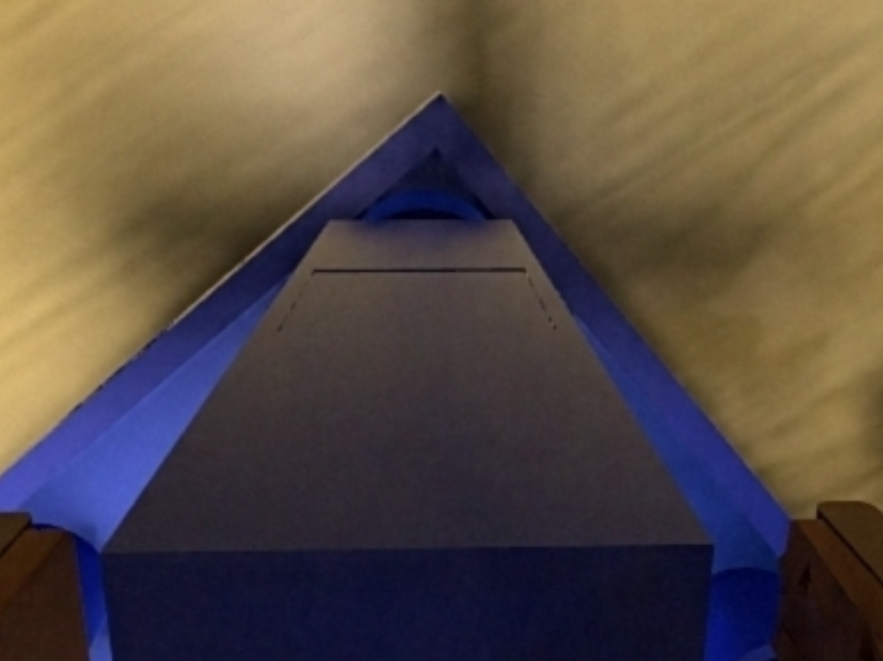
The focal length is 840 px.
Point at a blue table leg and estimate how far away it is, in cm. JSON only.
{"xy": [408, 639], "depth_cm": 4.1}
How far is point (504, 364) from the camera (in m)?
0.07
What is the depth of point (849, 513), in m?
0.06
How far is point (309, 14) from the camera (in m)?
0.16
